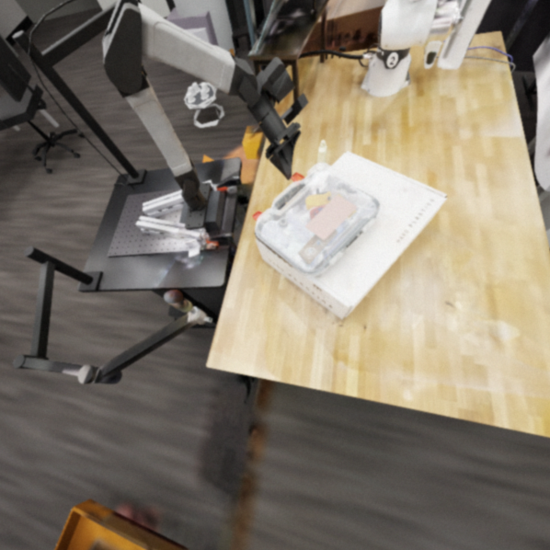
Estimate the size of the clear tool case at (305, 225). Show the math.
Physical span ≈ 27.5 cm
Opposite edges: (277, 255), (353, 178)
Span in pixels = √((353 - 277)² + (255 - 178)²) = 108 px
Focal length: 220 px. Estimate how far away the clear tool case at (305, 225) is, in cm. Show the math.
Depth = focal length × physical span / span in pixels = 220 × 27.5 / 108 = 56.0 cm
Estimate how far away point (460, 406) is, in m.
0.526
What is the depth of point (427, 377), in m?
0.557
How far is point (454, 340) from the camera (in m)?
0.573
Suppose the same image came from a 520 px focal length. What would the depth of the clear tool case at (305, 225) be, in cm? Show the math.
Depth = focal length × physical span / span in pixels = 520 × 27.5 / 108 = 132.4 cm
